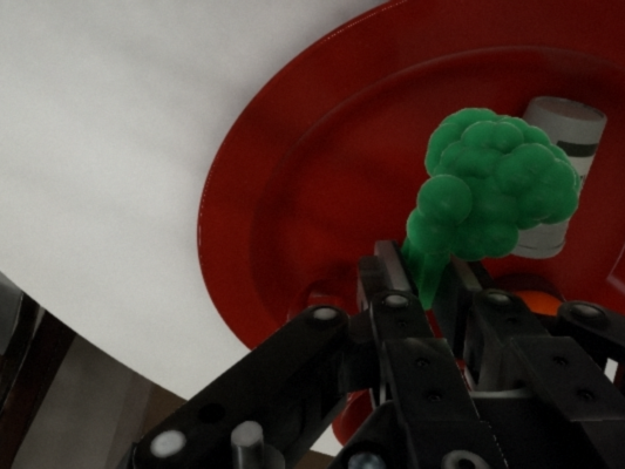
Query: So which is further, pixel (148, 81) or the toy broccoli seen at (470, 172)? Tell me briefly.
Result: Pixel (148, 81) is deeper.
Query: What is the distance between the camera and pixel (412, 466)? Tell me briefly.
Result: 7.2 cm from the camera.
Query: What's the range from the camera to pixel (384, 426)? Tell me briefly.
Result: Maybe 8.6 cm.
